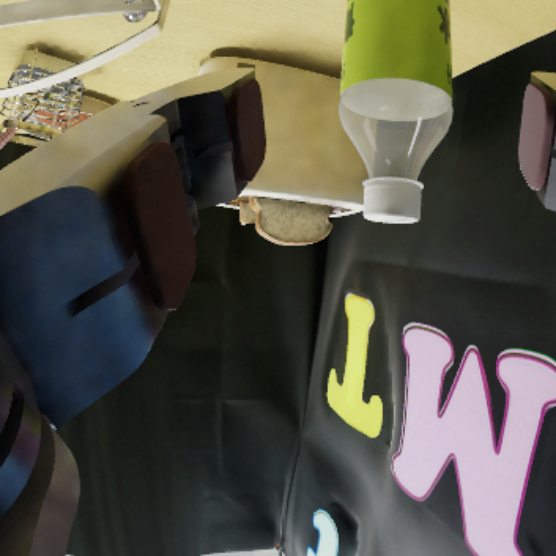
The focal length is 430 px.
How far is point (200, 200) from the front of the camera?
0.123m

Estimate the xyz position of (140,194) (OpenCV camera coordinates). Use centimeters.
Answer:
(-2.3, -1.3, 6.8)

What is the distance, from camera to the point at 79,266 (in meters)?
0.061

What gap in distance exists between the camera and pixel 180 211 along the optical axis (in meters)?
0.085

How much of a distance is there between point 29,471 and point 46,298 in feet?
0.081

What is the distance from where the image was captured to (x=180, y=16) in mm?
376

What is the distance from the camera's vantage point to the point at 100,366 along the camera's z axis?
69 millimetres

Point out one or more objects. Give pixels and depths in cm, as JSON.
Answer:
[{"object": "bread slice", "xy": [292, 229], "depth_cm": 48.9}]

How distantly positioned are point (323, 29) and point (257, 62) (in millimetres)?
91

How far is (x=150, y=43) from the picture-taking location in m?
0.434

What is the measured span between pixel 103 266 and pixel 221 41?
44.7cm

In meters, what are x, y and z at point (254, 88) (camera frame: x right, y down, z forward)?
(-0.009, -0.060, 0.129)

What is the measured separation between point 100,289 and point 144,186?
18mm

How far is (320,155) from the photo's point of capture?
47.2cm

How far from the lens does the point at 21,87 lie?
239 millimetres
